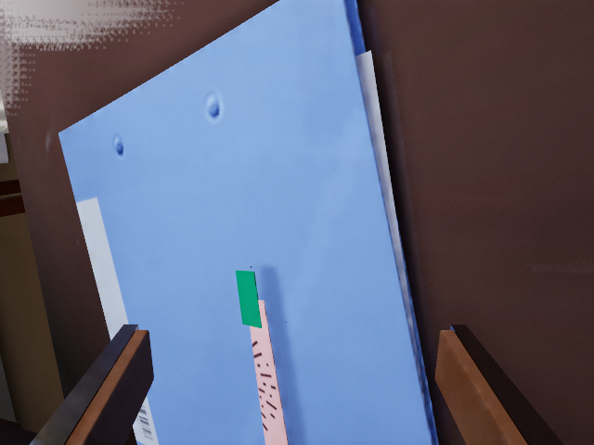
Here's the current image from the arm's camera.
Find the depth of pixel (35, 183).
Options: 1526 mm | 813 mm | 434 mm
434 mm
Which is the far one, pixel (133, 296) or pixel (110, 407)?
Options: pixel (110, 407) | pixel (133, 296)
pixel (133, 296)
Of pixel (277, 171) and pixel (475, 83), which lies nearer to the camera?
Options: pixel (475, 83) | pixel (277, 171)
pixel (475, 83)
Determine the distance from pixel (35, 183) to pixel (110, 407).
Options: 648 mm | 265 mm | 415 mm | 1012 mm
415 mm
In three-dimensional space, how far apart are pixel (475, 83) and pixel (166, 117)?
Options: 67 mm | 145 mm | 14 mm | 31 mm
145 mm
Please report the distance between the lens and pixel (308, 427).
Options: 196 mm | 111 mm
196 mm
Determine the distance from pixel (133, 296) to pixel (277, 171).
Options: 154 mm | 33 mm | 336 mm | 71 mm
154 mm
